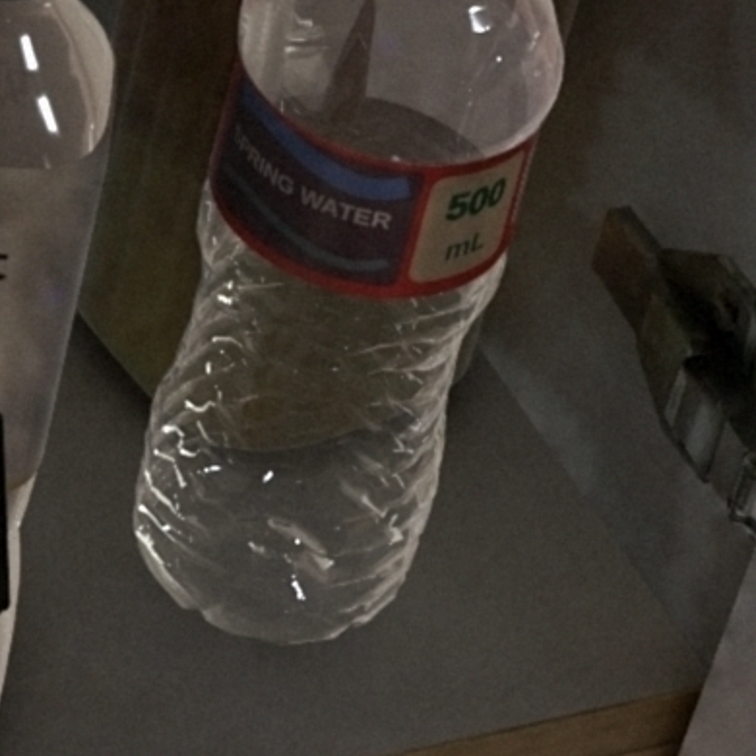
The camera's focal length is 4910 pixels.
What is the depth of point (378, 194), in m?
0.97
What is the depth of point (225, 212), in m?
1.00
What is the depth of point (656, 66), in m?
1.06
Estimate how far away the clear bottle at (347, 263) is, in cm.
101.1
